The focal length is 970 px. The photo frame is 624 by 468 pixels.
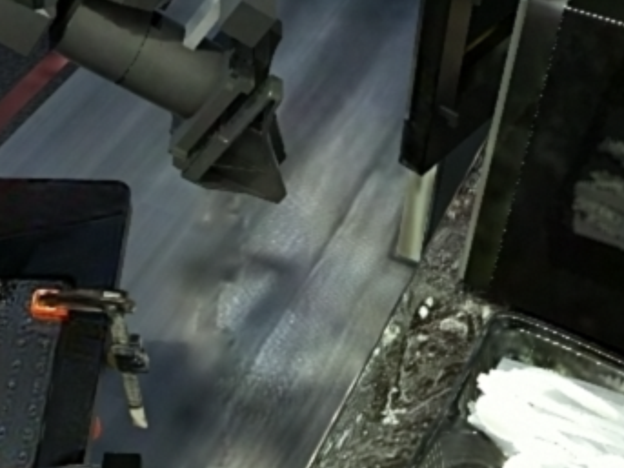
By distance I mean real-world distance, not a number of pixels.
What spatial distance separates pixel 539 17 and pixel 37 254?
0.604m

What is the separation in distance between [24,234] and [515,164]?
1.826ft

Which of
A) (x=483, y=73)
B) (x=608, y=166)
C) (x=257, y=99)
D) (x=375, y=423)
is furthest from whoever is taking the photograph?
(x=483, y=73)

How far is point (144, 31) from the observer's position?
2.038 ft

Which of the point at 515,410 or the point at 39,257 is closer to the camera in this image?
the point at 515,410

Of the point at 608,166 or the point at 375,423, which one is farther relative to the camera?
the point at 375,423

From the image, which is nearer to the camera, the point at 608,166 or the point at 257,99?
the point at 257,99

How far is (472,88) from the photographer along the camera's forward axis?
3.371 feet

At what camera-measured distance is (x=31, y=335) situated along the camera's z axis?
0.967 metres

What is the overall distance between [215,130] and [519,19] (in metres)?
0.237

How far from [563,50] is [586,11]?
3.5cm

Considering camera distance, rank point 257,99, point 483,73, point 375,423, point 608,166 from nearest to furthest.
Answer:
point 257,99, point 608,166, point 375,423, point 483,73

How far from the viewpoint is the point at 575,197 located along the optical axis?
0.807 meters

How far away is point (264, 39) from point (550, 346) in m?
0.373

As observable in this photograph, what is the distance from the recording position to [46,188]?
1.120 meters

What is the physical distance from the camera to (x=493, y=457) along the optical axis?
78.4 cm

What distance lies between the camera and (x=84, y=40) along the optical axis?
1.996 ft

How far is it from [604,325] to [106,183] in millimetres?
573

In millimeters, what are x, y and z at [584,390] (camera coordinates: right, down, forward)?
(221, 127, 809)

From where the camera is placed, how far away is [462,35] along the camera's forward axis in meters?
0.929

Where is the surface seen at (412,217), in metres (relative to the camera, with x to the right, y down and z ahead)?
(0.194, -0.032, 1.921)

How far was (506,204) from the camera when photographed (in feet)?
2.782

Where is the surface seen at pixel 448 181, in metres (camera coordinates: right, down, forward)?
(0.249, -0.097, 1.810)
